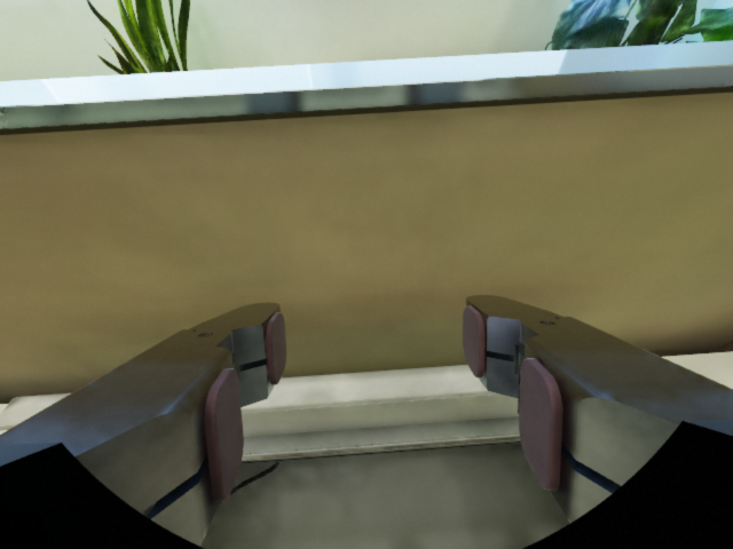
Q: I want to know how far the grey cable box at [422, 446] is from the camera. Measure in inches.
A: 10.9 inches
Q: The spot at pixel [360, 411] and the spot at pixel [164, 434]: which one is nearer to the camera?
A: the spot at pixel [164, 434]
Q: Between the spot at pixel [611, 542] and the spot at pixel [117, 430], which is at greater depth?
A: the spot at pixel [117, 430]
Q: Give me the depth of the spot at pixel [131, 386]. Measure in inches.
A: 2.8 inches
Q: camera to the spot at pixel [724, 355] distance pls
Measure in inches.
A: 12.7 inches
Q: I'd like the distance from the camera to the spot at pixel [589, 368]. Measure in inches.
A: 2.8 inches
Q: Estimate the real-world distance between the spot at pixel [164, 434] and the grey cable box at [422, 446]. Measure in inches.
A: 10.5 inches
